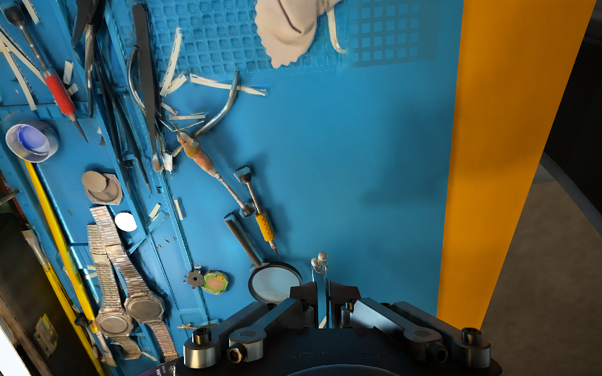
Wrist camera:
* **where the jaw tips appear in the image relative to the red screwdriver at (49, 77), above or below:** Below
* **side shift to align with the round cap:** Left 20.9 cm
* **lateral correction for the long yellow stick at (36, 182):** Left 22.5 cm
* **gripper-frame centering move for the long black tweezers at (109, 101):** Left 14.9 cm, then up 11.7 cm
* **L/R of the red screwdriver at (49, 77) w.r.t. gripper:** Left
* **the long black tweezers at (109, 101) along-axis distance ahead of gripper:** 5.2 cm
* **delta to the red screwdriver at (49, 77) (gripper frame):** Left 18.4 cm, then up 13.1 cm, then forward 4.1 cm
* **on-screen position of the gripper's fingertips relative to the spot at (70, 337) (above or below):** Above
